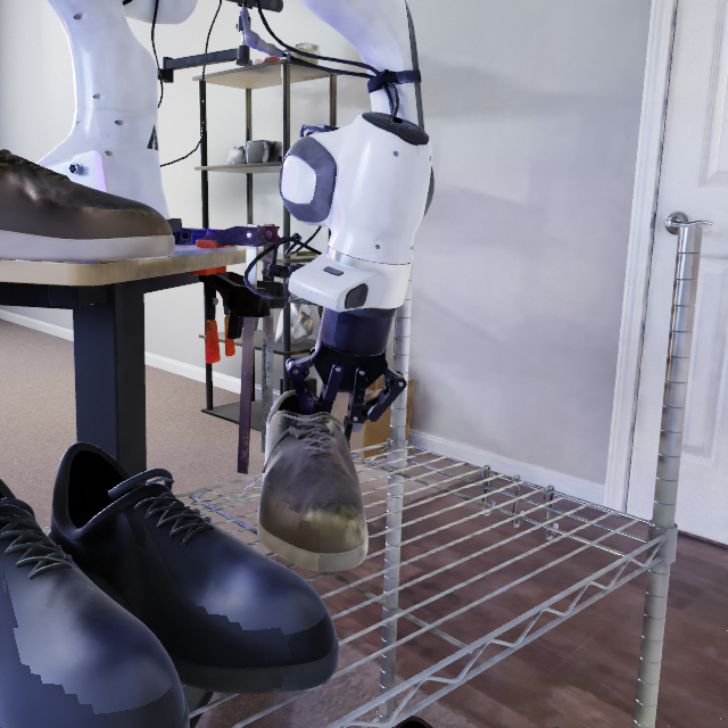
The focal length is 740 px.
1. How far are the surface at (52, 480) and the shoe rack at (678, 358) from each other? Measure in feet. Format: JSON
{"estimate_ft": 7.4}
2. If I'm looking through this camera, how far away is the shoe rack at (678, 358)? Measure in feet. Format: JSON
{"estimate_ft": 2.4}
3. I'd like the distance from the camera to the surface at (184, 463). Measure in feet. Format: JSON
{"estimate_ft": 8.8}
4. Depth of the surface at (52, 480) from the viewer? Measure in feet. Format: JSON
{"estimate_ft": 8.1}
